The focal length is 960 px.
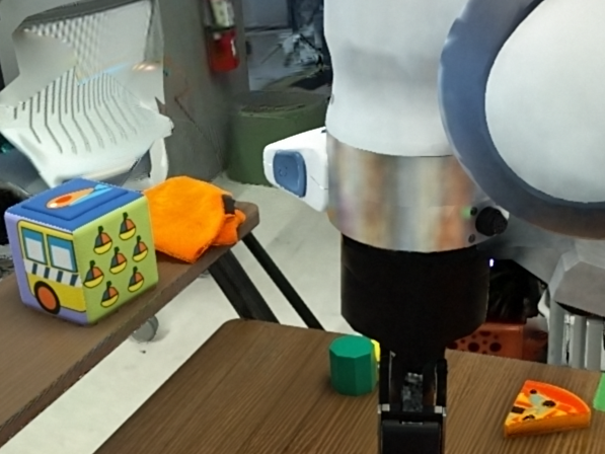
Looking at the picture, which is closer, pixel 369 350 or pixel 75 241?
pixel 75 241

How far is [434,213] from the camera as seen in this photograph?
423 millimetres

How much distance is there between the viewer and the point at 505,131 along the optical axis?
0.303 m

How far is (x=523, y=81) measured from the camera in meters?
0.294

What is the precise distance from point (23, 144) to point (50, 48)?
0.217 meters

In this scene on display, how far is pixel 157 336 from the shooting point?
242.0 centimetres

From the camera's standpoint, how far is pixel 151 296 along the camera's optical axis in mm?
749

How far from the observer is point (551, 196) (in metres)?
0.307

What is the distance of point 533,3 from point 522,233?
17.7 centimetres

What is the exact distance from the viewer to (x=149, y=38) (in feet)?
7.722

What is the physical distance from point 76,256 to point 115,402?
1.534 meters

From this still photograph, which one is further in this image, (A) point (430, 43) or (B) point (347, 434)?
(B) point (347, 434)

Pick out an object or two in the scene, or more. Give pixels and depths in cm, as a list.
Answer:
- toy pizza slice (525,414): 76.5 cm
- white chair (78,58): 215.2 cm
- colourful toy cube (92,229): 69.0 cm
- green octagonal block (359,361): 81.9 cm
- orange cloth (179,208): 86.2 cm

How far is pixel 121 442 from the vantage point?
79.2 centimetres

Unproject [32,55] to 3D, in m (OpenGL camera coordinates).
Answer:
(-0.589, 0.374, -2.108)

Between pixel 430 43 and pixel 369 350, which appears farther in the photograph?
pixel 369 350

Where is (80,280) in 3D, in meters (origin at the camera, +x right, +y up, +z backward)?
(-0.161, -0.039, -0.692)

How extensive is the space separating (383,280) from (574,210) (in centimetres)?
15.6
